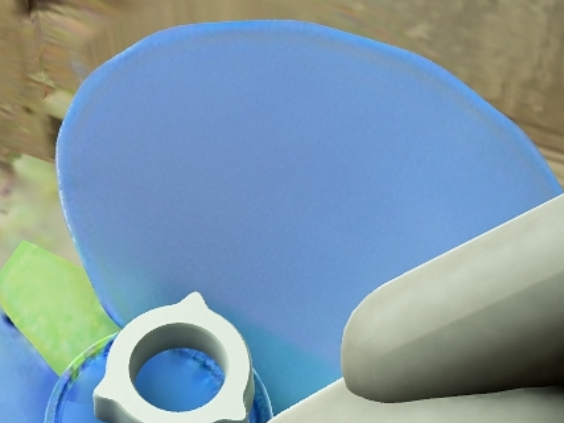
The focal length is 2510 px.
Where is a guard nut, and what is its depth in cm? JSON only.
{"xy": [208, 329], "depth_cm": 82.7}
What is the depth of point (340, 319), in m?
0.871
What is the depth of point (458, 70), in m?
1.373
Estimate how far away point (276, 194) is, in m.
0.888
